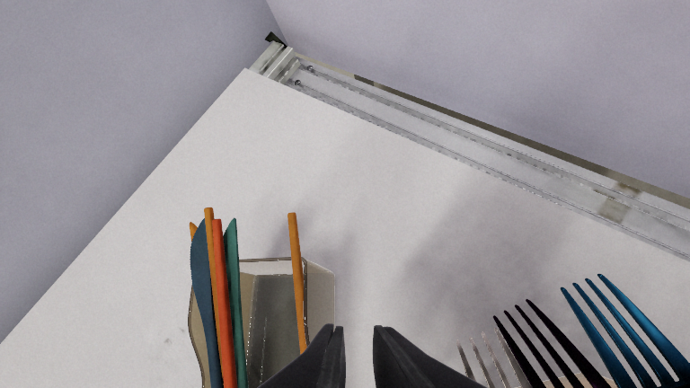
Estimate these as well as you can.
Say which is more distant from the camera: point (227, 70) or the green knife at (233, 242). Point (227, 70)
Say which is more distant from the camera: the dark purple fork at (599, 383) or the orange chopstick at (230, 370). The orange chopstick
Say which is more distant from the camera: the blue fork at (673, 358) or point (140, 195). Point (140, 195)
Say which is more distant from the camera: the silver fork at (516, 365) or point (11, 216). Point (11, 216)
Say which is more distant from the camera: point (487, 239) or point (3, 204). Point (3, 204)
